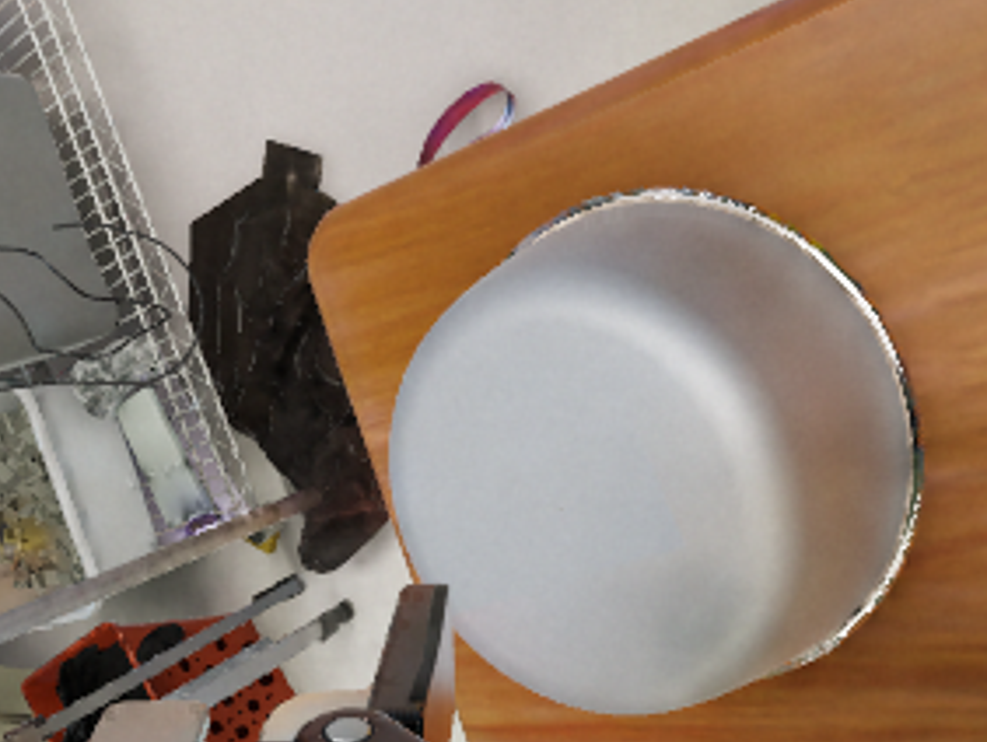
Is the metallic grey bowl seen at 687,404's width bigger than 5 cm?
Yes.

